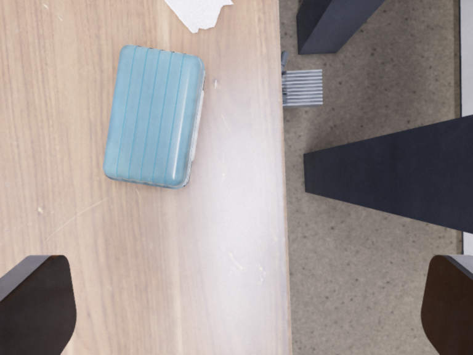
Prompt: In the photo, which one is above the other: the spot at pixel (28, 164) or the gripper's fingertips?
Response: the spot at pixel (28, 164)

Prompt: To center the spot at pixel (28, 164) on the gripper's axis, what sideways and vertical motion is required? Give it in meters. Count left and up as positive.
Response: +0.205, -0.027

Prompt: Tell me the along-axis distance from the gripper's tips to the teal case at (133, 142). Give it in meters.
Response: 0.195

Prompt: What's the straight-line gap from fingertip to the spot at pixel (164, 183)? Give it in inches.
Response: 8.1

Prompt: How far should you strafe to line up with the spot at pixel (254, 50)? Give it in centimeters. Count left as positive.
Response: -1.5

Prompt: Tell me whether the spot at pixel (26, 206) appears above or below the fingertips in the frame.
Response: above

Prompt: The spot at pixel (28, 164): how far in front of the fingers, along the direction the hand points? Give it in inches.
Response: 9.2

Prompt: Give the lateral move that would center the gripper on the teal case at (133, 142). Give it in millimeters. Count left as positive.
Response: +88

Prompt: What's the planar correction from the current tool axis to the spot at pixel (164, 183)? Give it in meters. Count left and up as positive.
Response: +0.065, -0.034

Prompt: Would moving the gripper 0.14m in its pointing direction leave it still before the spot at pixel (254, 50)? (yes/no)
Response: yes

